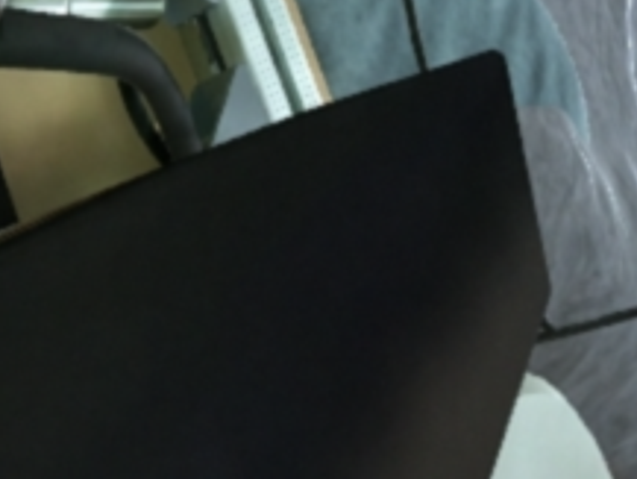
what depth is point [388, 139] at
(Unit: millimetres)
176 millimeters
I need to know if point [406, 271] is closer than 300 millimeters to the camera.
yes
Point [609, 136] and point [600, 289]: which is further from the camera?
point [609, 136]
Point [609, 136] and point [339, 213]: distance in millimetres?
1184 millimeters
